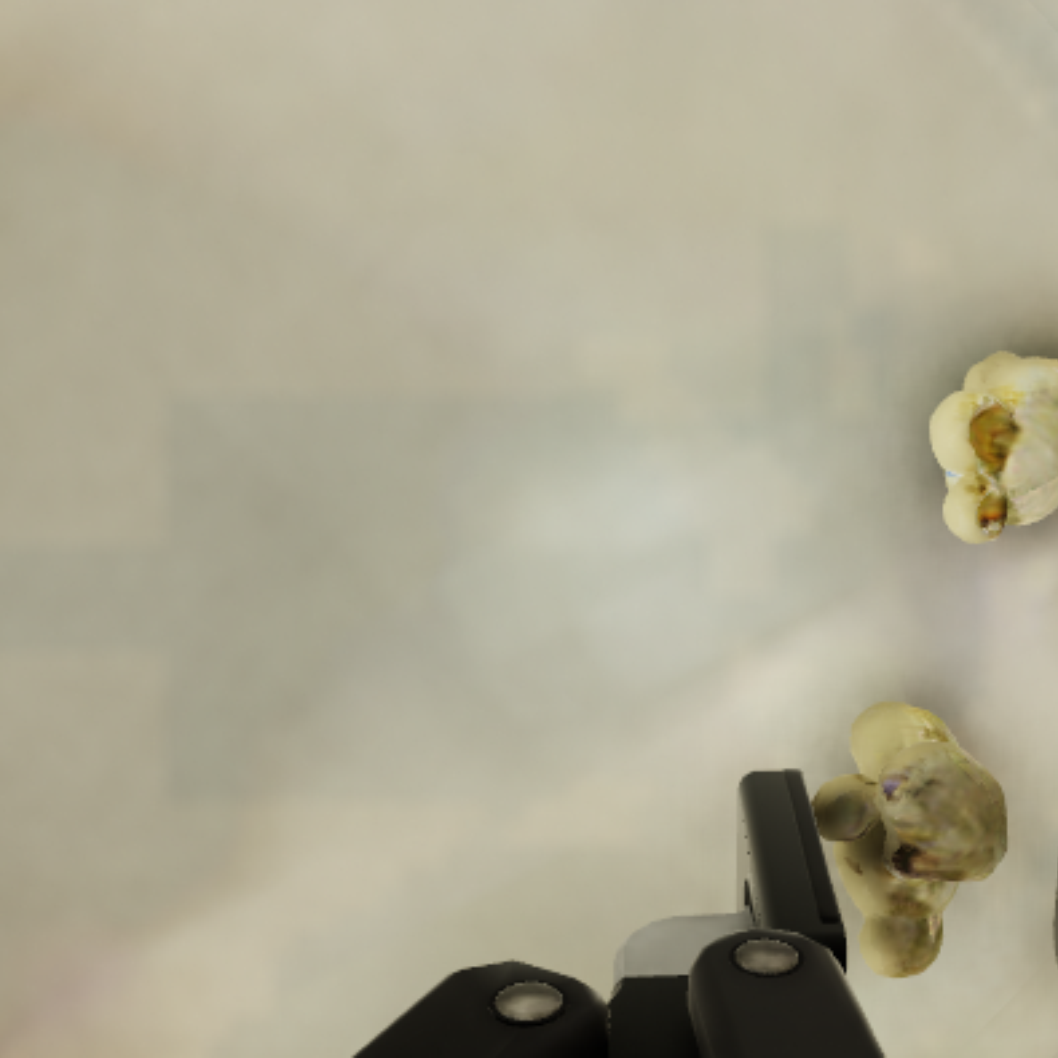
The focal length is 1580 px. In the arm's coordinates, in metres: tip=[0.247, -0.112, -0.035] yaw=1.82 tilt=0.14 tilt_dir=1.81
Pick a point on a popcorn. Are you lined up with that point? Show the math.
Popcorn: at (1016, 429)
Spot straight below the gripper: (884, 784)
Gap right in the image: about 0.011 m
Gap up in the image: about 0.043 m
Image right, in the arm's axes = (cos(yaw), sin(yaw)) = (cos(1.82), sin(1.82)) = (-0.247, 0.969)
Image up, in the arm's axes = (-sin(yaw), cos(yaw)) = (-0.969, -0.247)
Move = gap right * image right + gap up * image up = 0.011 * (-0.247, 0.969) + 0.043 * (-0.969, -0.247) = (-0.044, 0.000) m
New position = tip + move = (0.247, -0.112) + (-0.044, 0.000) = (0.203, -0.112) m
Length of the move = sqrt((-0.044)^2 + 0.000^2) = 0.044 m
Lined up (within 0.02 m)? 0.044 >= 0.02, so no
